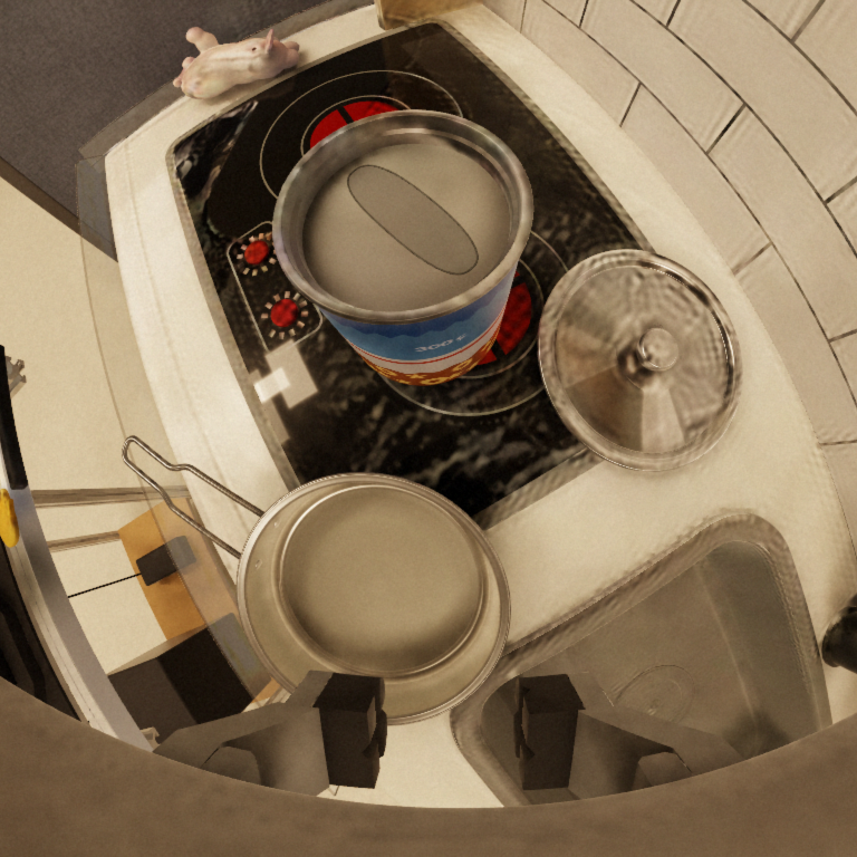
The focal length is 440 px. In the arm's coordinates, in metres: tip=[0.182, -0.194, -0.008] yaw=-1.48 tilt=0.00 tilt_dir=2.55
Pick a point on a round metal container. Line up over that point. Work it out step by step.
Round metal container: at (309, 565)
Where the gripper would land: (454, 591)
Error right in the image ≈ -0.058 m
Error up in the image ≈ 0.010 m
Image right, in the arm's axes = (cos(yaw), sin(yaw)) = (cos(-1.48), sin(-1.48)) = (0.091, -0.996)
Image up, in the arm's axes = (-sin(yaw), cos(yaw)) = (0.996, 0.091)
Move = error right * image right + error up * image up = -0.058 * (0.091, -0.996) + 0.010 * (0.996, 0.091) = (0.005, 0.059) m
Target = tip + move = (0.182, -0.194) + (0.005, 0.059) = (0.187, -0.135) m
Length of the move = sqrt(0.005^2 + 0.059^2) = 0.059 m
Lined up before moving (within 0.02 m)? 0.059 >= 0.02, so no
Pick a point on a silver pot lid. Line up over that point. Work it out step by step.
Silver pot lid: at (624, 310)
Where the gripper would land: (454, 591)
Error right in the image ≈ 0.071 m
Error up in the image ≈ 0.114 m
Image right, in the arm's axes = (cos(yaw), sin(yaw)) = (cos(-1.48), sin(-1.48)) = (0.091, -0.996)
Image up, in the arm's axes = (-sin(yaw), cos(yaw)) = (0.996, 0.091)
Move = error right * image right + error up * image up = 0.071 * (0.091, -0.996) + 0.114 * (0.996, 0.091) = (0.120, -0.060) m
Target = tip + move = (0.182, -0.194) + (0.120, -0.060) = (0.302, -0.254) m
Length of the move = sqrt(0.120^2 + (-0.060)^2) = 0.134 m
Lined up before moving (within 0.02 m)? 0.134 >= 0.02, so no
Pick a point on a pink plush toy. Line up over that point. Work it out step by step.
Pink plush toy: at (214, 73)
Where the gripper would land: (454, 591)
Error right in the image ≈ -0.143 m
Error up in the image ≈ 0.274 m
Image right, in the arm's axes = (cos(yaw), sin(yaw)) = (cos(-1.48), sin(-1.48)) = (0.091, -0.996)
Image up, in the arm's axes = (-sin(yaw), cos(yaw)) = (0.996, 0.091)
Move = error right * image right + error up * image up = -0.143 * (0.091, -0.996) + 0.274 * (0.996, 0.091) = (0.260, 0.167) m
Target = tip + move = (0.182, -0.194) + (0.260, 0.167) = (0.442, -0.027) m
Length of the move = sqrt(0.260^2 + 0.167^2) = 0.309 m
Lined up before moving (within 0.02 m)? 0.309 >= 0.02, so no
